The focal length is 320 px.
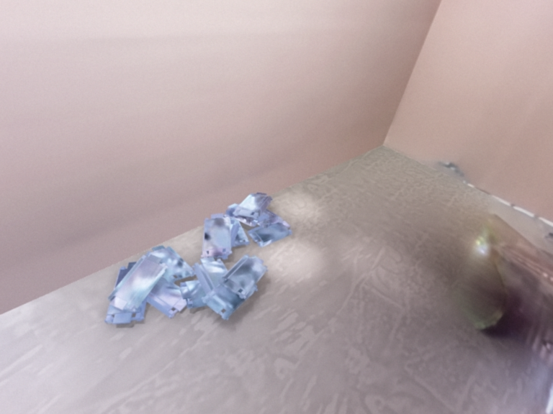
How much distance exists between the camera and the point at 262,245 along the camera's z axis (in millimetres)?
359

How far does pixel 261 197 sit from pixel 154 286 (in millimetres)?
158

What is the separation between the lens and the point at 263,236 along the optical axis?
361 mm

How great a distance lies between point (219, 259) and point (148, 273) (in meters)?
0.067

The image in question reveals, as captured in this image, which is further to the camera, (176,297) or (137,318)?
(176,297)

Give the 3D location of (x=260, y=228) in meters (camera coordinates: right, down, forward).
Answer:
(-0.019, 0.025, 0.371)

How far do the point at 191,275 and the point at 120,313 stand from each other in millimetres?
68

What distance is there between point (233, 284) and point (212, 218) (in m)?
0.103

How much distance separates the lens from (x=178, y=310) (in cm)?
27.4

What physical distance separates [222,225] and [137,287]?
10.6cm

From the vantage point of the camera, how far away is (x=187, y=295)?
10.85 inches

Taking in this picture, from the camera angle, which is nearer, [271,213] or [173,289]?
[173,289]

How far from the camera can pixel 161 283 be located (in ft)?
0.953

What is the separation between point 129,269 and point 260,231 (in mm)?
142

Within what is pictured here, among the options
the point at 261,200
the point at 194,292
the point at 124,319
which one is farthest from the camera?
the point at 261,200

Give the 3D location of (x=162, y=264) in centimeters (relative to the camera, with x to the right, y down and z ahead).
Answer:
(-10.1, 5.1, 28.2)

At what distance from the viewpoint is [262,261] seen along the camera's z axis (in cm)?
30.6

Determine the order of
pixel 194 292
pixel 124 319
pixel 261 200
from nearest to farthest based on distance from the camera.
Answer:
pixel 124 319
pixel 194 292
pixel 261 200

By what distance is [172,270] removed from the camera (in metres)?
0.295

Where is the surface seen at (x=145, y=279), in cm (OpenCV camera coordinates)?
(-11.0, 6.2, 27.0)

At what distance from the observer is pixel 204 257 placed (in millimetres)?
320

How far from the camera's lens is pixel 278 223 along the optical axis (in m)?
0.384

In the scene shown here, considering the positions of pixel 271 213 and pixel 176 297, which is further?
pixel 271 213
